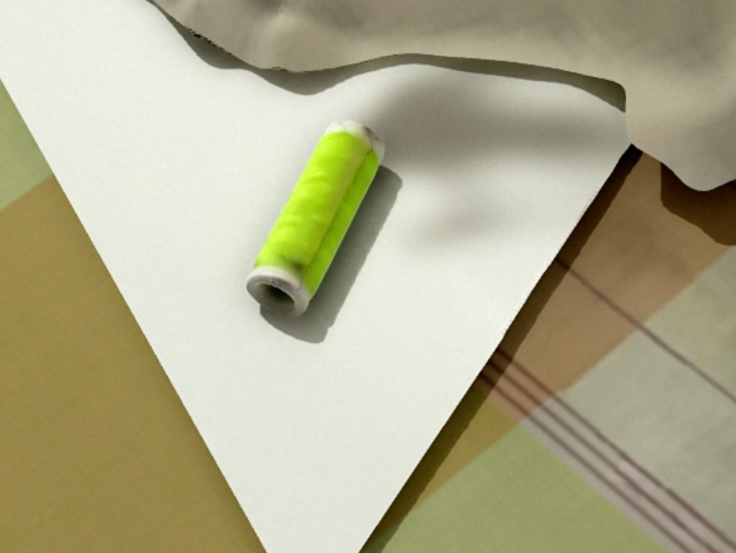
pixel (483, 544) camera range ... 523 millimetres.
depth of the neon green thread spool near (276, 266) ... 550 millimetres.
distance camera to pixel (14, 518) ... 536 millimetres.
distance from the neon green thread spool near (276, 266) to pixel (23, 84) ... 133 millimetres.
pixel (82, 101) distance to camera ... 615 millimetres.
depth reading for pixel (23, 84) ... 621 millimetres.
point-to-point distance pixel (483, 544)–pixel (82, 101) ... 212 millimetres.
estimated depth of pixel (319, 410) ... 543 millimetres.
